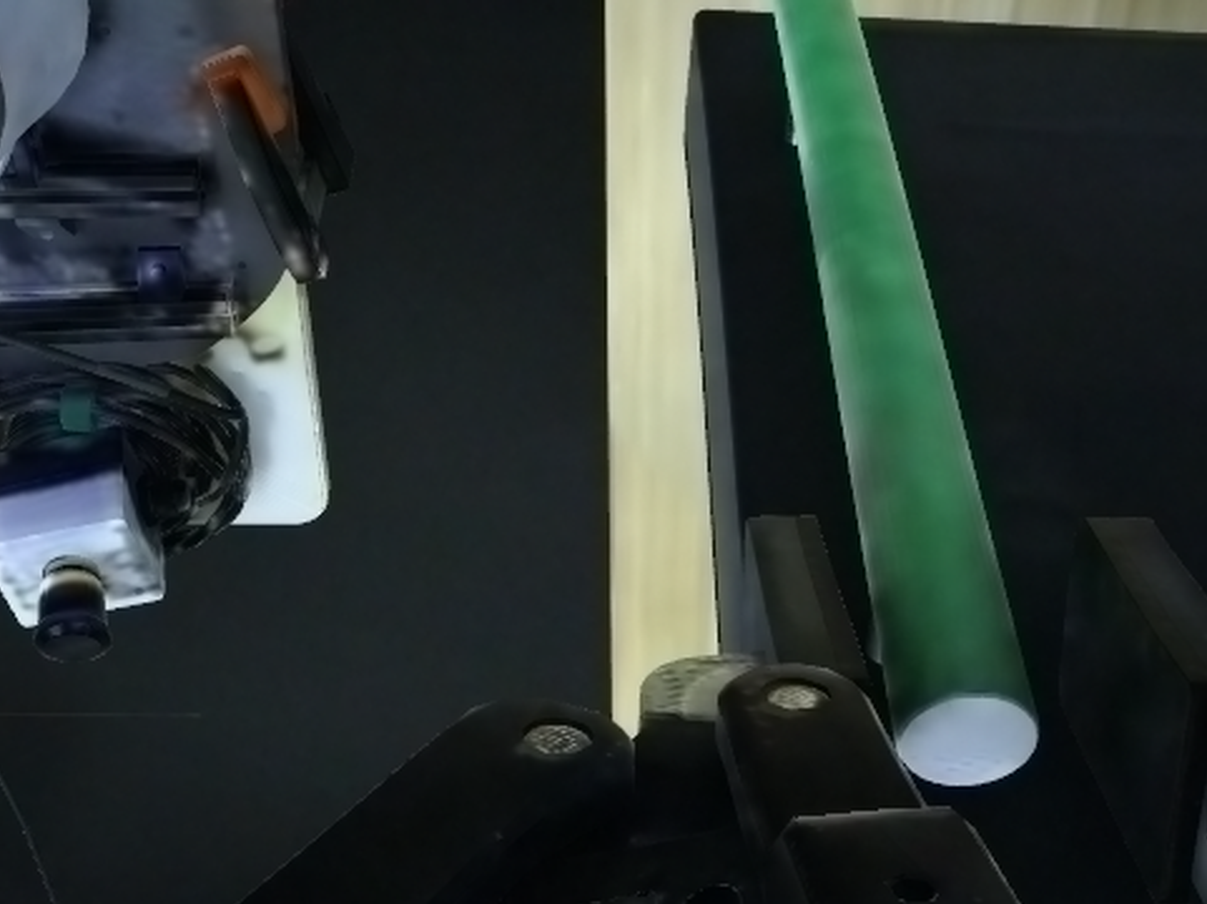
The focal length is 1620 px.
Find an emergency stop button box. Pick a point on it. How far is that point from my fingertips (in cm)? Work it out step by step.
Where the fingertips would meet: pixel (939, 607), depth ≈ 16.9 cm
Emergency stop button box: pixel (91, 533), depth ≈ 79.3 cm
Forward = object depth − fingertip depth = 79.3 − 16.9 = 62.4 cm
Right of the fingertips ≈ -27.4 cm
Down from the fingertips ≈ 0.4 cm
Straight-line distance = √(forward² + right² + down²) = √(62.4² + (-27.4)² + 0.4²) = 68.2 cm
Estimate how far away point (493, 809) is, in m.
0.110
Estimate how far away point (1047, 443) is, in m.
0.228
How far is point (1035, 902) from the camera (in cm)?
16.8
